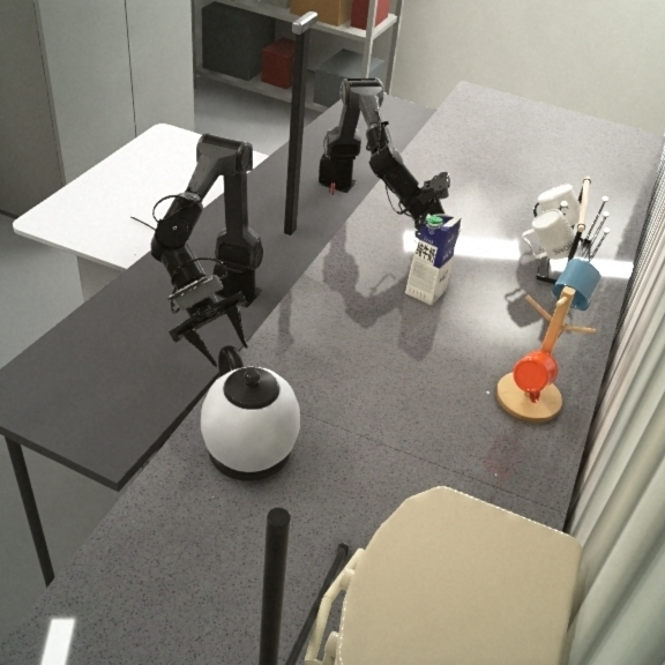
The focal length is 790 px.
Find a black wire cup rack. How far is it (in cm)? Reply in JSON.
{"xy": [580, 226], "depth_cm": 179.6}
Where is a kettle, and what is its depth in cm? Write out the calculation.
Pixel: (252, 439)
Opposite edges: (203, 402), (297, 433)
Size in pixels = √((297 − 203)² + (433 − 402)²) = 99 px
Physical size ≈ 16.7 cm
Depth = focal length × physical size / size in pixels = 790 × 16.7 / 99 = 133.3 cm
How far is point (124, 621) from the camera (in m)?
1.149
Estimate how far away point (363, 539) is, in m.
1.303
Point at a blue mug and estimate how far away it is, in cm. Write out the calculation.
Pixel: (584, 283)
Opposite edges: (562, 273), (593, 293)
Size in pixels = √((593 − 562)² + (293 − 273)²) = 37 px
Physical size ≈ 6.6 cm
Depth = focal length × physical size / size in pixels = 790 × 6.6 / 37 = 140.9 cm
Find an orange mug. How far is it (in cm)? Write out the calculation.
Pixel: (528, 371)
Opposite edges: (522, 359), (548, 385)
Size in pixels = √((548 − 522)² + (385 − 359)²) = 37 px
Physical size ≈ 6.8 cm
Depth = focal length × physical size / size in pixels = 790 × 6.8 / 37 = 145.2 cm
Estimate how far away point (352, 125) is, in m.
2.113
